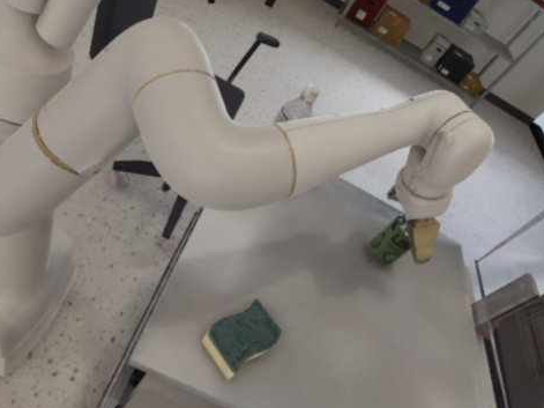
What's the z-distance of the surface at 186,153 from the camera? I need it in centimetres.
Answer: 41.3 centimetres
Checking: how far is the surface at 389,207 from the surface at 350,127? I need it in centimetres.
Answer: 57.4 centimetres
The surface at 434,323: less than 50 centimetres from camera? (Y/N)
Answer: N
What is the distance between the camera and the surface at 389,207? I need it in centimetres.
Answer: 103.8 centimetres
